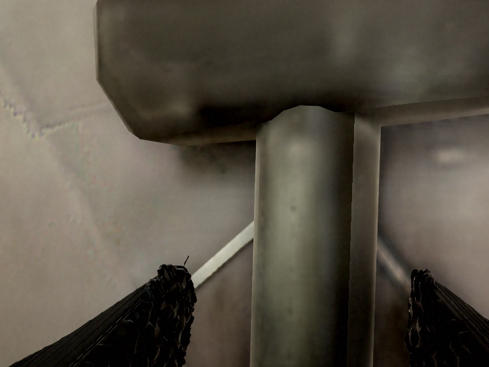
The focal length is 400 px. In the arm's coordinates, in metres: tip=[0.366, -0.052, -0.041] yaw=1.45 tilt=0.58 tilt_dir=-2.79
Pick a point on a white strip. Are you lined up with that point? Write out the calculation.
White strip: at (198, 274)
Spot straight below the gripper: (308, 281)
Offset right in the picture ≈ -0.035 m
Offset up in the picture ≈ -0.002 m
Picture right, in the arm's axes = (cos(yaw), sin(yaw)) = (cos(1.45), sin(1.45)) = (0.121, 0.993)
Picture up, in the arm's axes = (-sin(yaw), cos(yaw)) = (-0.993, 0.121)
Move = offset right * picture right + offset up * picture up = -0.035 * (0.121, 0.993) + (-0.002) * (-0.993, 0.121) = (-0.002, -0.035) m
Goal = tip + move = (0.366, -0.052) + (-0.002, -0.035) = (0.364, -0.087) m
Length of the move = sqrt((-0.002)^2 + (-0.035)^2) = 0.035 m
Lined up (within 0.02 m)? 0.035 >= 0.02, so no
